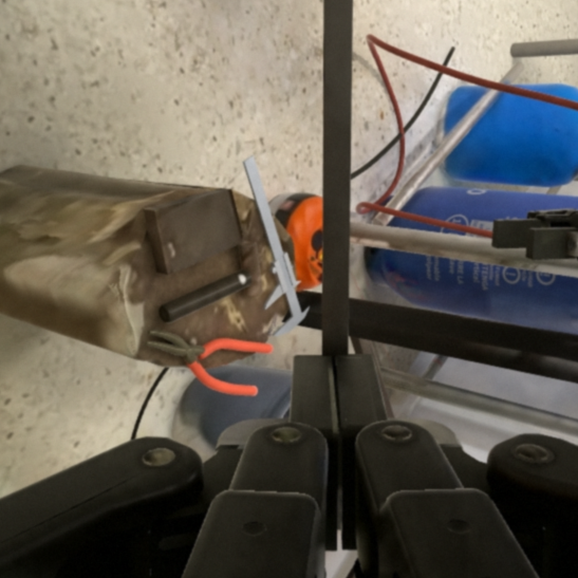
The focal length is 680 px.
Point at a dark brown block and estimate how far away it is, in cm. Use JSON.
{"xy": [180, 241], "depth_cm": 68.0}
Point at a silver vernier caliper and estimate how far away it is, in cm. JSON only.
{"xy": [285, 275], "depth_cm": 83.6}
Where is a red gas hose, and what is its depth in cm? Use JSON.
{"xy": [497, 87], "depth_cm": 117.8}
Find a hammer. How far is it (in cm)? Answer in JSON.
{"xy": [249, 269], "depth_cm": 76.7}
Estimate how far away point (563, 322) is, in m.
1.38
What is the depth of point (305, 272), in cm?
129.0
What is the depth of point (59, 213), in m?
0.77
